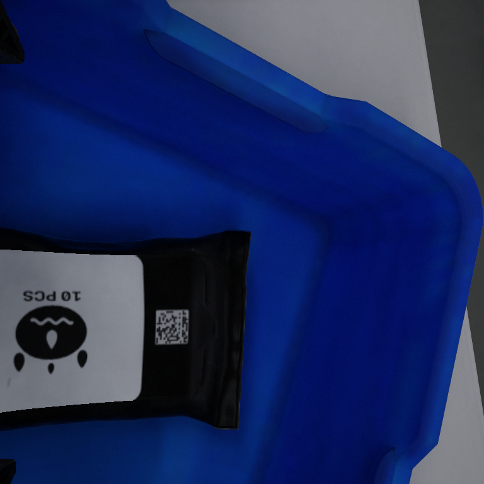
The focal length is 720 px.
gripper approach offset of pixel [118, 479]: 10 centimetres
lateral correction for pixel [404, 198]: right
the black packet from gripper fingertips: 7 centimetres
